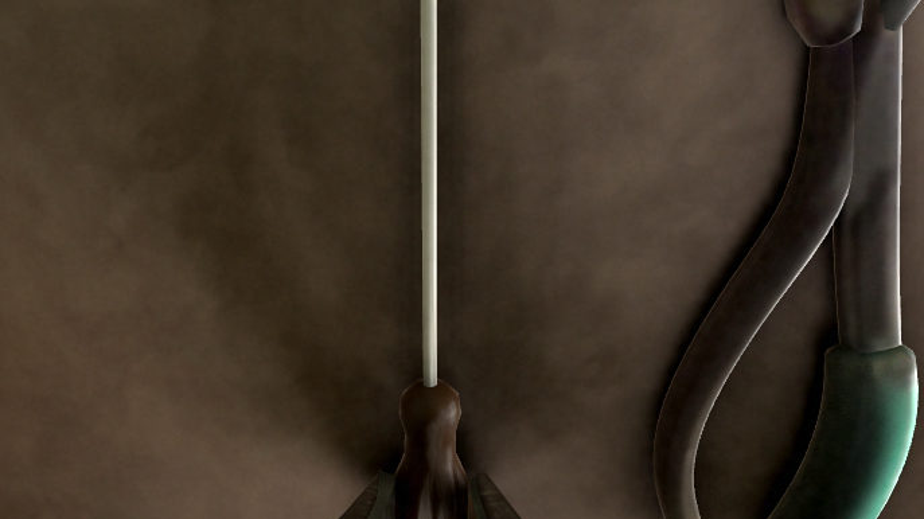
the pliers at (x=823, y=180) sideways distance from gripper: right by 8cm
fingertips to the pliers along approach axis: 2cm
